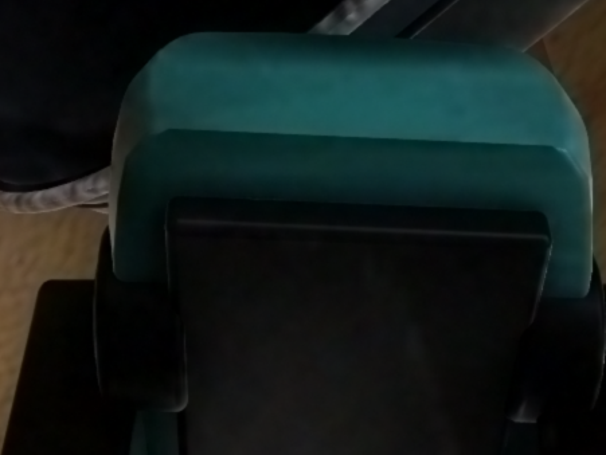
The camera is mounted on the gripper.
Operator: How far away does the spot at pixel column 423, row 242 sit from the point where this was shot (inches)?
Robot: 2.7 inches
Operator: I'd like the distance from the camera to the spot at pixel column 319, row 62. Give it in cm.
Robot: 7.2 centimeters
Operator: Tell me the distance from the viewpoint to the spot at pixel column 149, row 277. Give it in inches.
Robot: 2.8 inches
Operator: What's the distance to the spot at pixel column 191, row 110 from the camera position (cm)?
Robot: 6.8 centimeters
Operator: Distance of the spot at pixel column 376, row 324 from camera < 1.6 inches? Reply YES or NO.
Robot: NO
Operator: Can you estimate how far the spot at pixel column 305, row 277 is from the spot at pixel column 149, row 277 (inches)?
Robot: 0.3 inches
